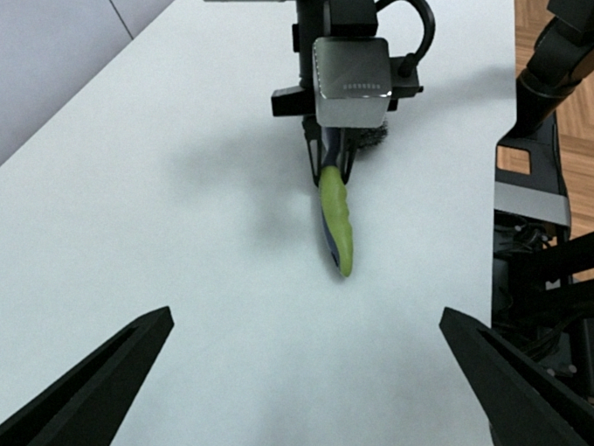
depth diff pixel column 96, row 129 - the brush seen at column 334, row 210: 9.9 centimetres
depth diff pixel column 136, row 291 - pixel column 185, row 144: -8.1 centimetres
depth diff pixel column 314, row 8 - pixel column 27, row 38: -14.1 centimetres
